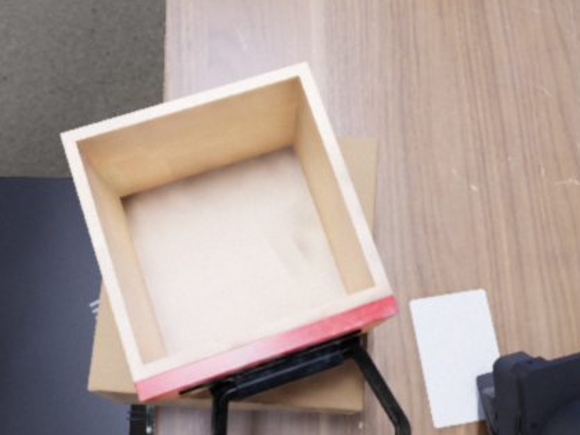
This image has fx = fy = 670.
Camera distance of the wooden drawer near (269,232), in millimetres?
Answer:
Maybe 375 mm.
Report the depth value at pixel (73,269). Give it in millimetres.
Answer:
Approximately 1099 mm.
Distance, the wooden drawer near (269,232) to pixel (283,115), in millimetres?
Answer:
About 68 mm.
